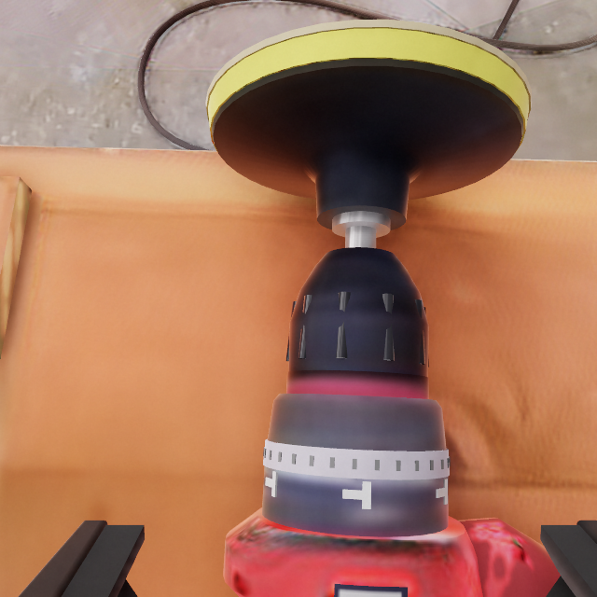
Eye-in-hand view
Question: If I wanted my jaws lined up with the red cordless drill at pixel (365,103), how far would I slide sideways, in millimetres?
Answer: 8 mm to the right

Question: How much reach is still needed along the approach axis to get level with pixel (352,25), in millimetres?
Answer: 17 mm

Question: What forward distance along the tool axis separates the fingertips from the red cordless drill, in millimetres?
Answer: 27 mm

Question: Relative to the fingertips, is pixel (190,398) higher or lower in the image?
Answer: higher

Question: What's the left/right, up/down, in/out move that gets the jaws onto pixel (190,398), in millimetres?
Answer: 45 mm to the left, 9 mm up, 71 mm forward

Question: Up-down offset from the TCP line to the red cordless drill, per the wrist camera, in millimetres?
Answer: 98 mm up

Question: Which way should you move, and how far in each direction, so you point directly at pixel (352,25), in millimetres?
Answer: 3 mm to the right, 113 mm up

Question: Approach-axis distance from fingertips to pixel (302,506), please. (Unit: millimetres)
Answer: 8 mm

